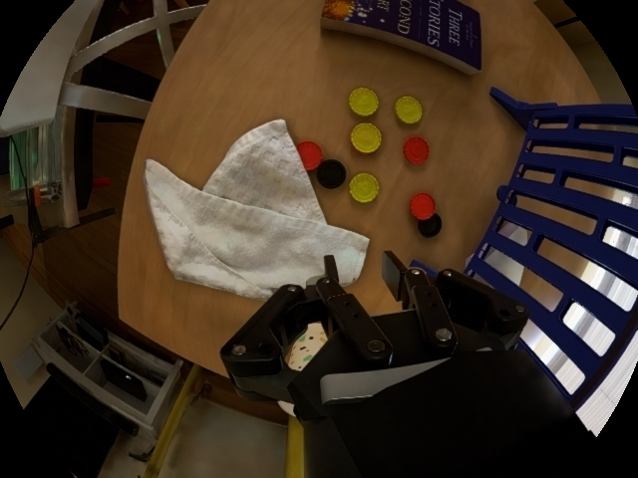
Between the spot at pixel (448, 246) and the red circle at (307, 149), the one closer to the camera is the red circle at (307, 149).
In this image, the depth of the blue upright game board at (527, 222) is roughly 16 centimetres.
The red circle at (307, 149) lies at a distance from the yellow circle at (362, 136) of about 6 centimetres.
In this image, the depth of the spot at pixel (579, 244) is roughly 10 centimetres.
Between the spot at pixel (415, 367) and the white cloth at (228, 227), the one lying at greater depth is the white cloth at (228, 227).
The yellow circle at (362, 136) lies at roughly 22 centimetres from the camera.
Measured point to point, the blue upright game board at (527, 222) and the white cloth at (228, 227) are 32 centimetres apart.
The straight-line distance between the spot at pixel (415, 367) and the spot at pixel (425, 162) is 24 centimetres.
